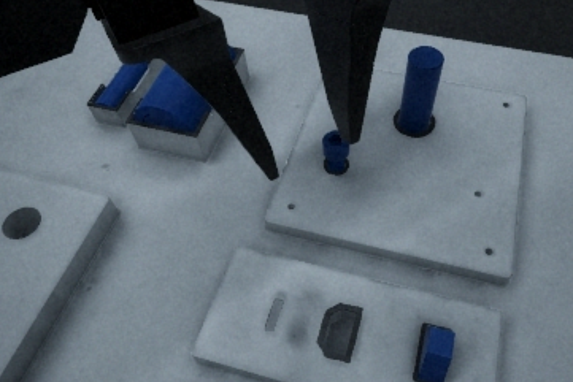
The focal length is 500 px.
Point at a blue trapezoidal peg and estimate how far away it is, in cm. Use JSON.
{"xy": [434, 363], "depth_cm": 17.9}
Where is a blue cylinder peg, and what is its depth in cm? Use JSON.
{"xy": [427, 81], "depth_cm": 22.4}
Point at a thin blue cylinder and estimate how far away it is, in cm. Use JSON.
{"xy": [127, 75], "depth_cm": 27.3}
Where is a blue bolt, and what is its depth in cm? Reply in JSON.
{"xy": [335, 162], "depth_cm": 23.6}
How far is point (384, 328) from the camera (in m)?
0.198
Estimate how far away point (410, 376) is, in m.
0.188
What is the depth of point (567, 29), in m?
0.317
